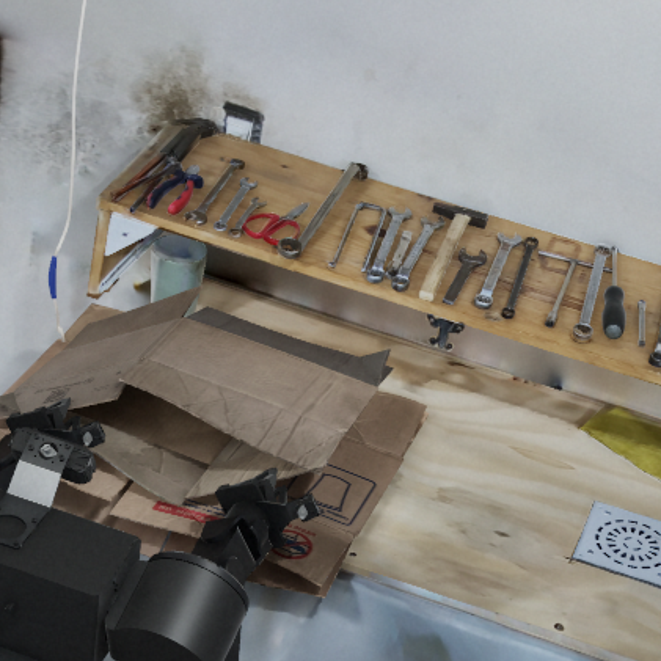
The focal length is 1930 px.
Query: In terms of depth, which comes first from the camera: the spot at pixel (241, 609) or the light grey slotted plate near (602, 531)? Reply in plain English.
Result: That's the spot at pixel (241, 609).
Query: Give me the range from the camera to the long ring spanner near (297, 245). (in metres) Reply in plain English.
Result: It's roughly 2.83 m from the lens.
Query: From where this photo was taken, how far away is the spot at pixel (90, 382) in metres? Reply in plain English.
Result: It's about 2.75 m away.
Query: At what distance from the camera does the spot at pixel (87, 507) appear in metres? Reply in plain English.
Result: The camera is 2.77 m from the spot at pixel (87, 507).
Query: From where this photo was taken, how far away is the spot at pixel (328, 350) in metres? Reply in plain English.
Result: The spot at pixel (328, 350) sits about 2.94 m away.
